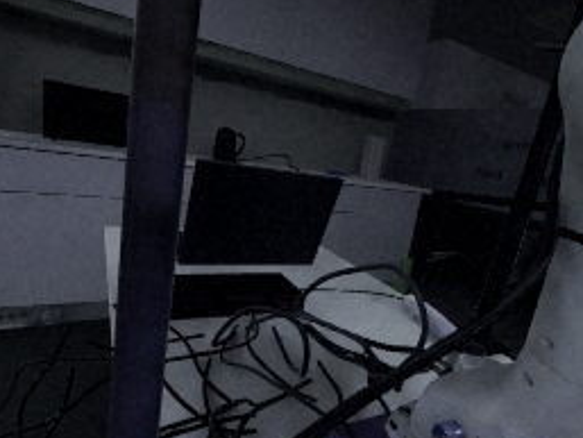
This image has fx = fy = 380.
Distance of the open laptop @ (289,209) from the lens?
88.1 centimetres
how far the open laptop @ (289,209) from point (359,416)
51.9 centimetres
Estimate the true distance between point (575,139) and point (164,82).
23.4 centimetres
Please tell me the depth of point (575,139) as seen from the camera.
20.8 centimetres
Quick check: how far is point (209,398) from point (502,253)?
51.7 centimetres
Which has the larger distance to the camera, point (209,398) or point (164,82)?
Point (209,398)
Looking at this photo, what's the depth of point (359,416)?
43.4 centimetres
